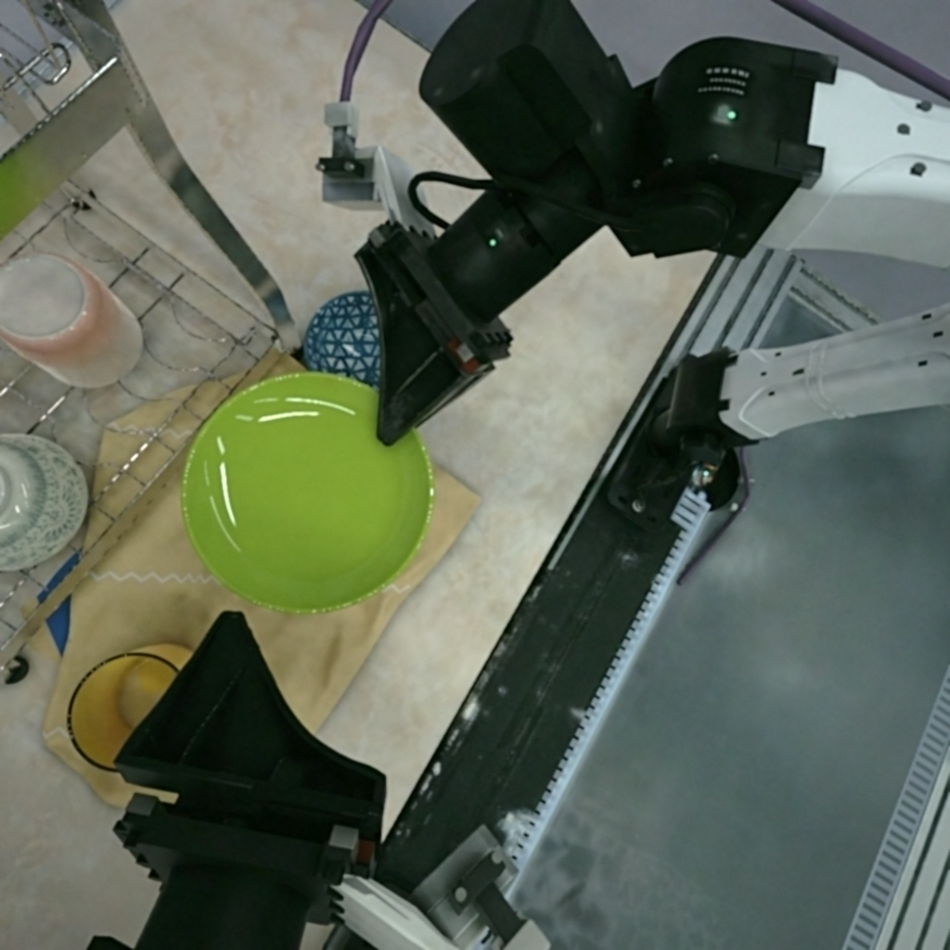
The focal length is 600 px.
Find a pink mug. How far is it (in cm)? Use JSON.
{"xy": [59, 312], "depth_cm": 45.9}
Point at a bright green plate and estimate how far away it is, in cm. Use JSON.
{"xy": [310, 481], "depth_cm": 38.9}
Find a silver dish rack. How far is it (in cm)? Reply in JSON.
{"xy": [86, 109], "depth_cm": 26.2}
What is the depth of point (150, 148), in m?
0.36
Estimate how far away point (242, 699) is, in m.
0.27
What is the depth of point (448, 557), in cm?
61.6
